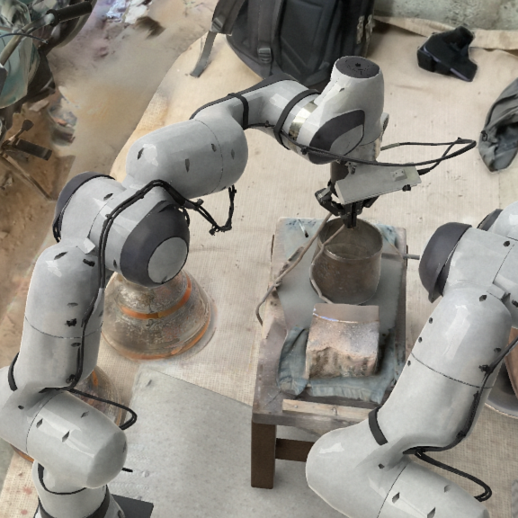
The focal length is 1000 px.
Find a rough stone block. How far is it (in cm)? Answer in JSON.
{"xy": [334, 352], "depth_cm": 171.2}
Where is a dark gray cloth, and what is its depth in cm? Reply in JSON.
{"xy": [514, 120], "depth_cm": 249.0}
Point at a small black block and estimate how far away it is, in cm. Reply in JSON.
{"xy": [450, 46], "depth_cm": 273.6}
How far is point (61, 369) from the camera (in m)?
1.369
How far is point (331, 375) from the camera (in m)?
1.768
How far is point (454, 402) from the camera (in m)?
1.252
